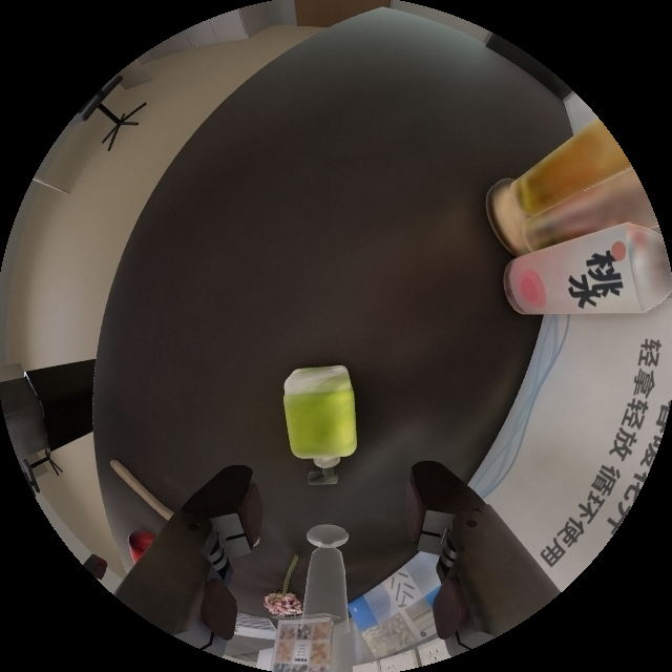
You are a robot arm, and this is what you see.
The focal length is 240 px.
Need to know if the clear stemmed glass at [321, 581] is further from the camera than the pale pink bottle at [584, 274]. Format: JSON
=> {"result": true}
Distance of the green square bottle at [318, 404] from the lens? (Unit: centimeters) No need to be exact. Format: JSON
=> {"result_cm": 16}
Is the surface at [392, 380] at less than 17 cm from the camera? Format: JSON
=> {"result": false}
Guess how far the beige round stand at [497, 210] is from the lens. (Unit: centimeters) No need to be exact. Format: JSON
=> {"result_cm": 19}
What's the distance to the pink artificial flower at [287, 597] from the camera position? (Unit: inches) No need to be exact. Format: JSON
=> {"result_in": 8}
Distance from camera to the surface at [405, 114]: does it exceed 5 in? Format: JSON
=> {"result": true}
